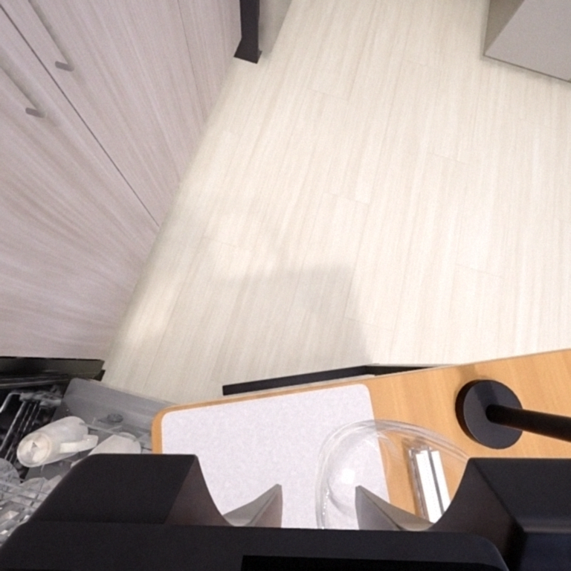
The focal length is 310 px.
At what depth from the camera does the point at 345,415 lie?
26.4 centimetres

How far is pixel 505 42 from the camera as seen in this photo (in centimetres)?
130.3

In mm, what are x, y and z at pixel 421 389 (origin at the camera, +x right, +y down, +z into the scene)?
(121, 93, 274)

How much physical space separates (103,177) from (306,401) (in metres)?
0.635

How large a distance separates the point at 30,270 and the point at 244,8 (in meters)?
1.171

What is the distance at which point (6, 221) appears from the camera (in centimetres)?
45.5

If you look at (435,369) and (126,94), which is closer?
(435,369)

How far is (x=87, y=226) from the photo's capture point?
0.632 m

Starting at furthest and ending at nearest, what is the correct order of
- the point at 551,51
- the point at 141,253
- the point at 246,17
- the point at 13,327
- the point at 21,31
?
the point at 551,51
the point at 246,17
the point at 141,253
the point at 13,327
the point at 21,31

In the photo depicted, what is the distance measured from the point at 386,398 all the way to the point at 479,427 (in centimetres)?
7.8

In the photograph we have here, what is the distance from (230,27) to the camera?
1059 millimetres

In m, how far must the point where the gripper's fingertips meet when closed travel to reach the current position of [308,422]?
0.123

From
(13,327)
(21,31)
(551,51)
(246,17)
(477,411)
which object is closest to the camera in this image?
(477,411)

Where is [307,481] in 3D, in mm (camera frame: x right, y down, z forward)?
(18, 159, 249)

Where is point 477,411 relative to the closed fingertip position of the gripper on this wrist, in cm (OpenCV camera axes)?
(14.9, 1.3, 12.1)

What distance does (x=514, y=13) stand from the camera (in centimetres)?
121.2

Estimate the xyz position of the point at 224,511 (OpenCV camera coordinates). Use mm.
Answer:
(-48, 177, 240)

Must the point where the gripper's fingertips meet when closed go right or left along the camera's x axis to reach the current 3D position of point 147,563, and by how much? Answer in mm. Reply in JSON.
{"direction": "left", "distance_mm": 30}

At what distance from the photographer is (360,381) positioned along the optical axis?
27.3cm

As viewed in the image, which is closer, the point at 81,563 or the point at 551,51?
the point at 81,563

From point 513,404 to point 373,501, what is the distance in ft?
0.760

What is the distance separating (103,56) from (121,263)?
44.9 centimetres

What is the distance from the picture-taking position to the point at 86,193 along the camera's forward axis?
60.3cm

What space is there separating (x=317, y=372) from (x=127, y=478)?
0.933 meters

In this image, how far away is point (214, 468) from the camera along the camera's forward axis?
24.7 cm

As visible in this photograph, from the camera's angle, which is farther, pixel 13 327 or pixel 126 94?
pixel 126 94

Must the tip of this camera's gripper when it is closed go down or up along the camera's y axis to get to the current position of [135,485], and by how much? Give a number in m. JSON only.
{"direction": "up", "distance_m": 0.066}
